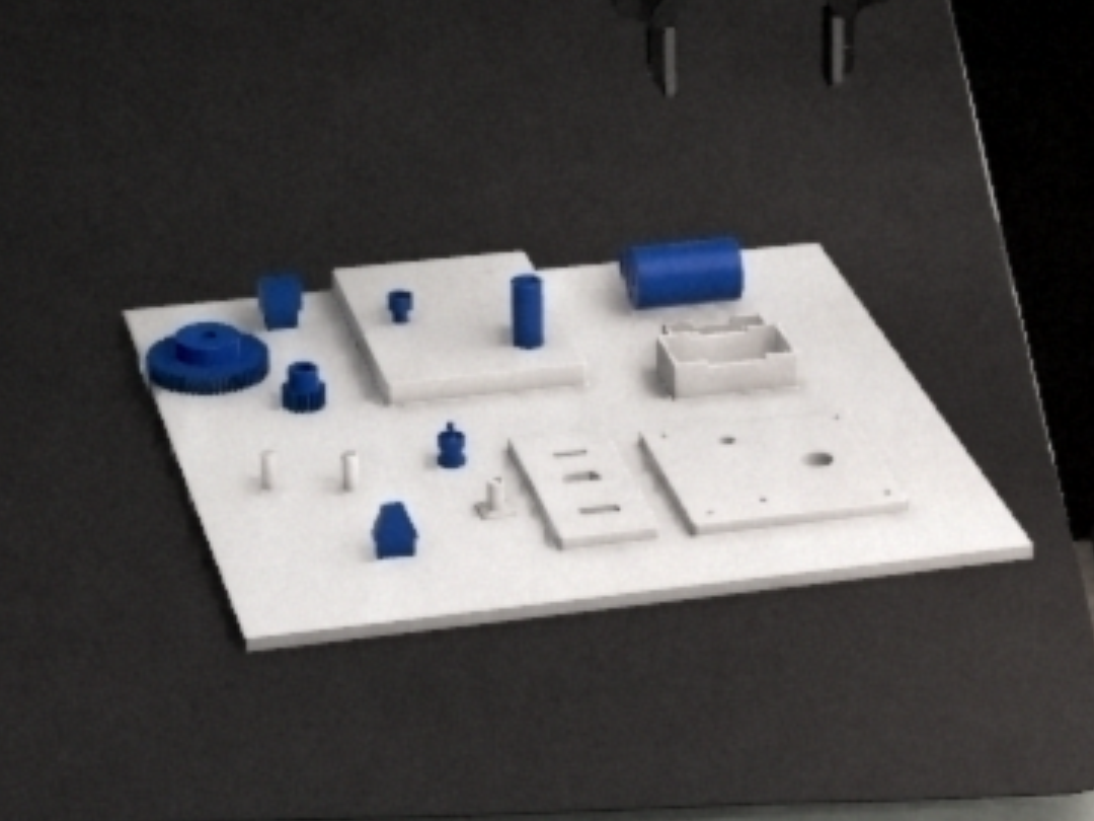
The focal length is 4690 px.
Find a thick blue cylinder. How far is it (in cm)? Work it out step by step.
Pixel: (670, 269)
Edge pixels: (626, 280), (743, 268)
Size in pixels = sqrt((743 - 626)**2 + (280 - 268)**2) = 118 px
Physical size ~ 6.3 cm
Distance from the camera = focal length * physical size / size in pixels = 4690 * 6.3 / 118 = 250.4 cm
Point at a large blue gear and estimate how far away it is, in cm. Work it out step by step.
Pixel: (192, 363)
Edge pixels: (145, 358), (270, 358)
Size in pixels = 270 - 145 = 125 px
Physical size ~ 6.4 cm
Distance from the camera = focal length * physical size / size in pixels = 4690 * 6.4 / 125 = 240.1 cm
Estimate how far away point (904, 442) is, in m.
2.38
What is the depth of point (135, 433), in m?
2.37
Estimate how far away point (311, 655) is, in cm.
216.9
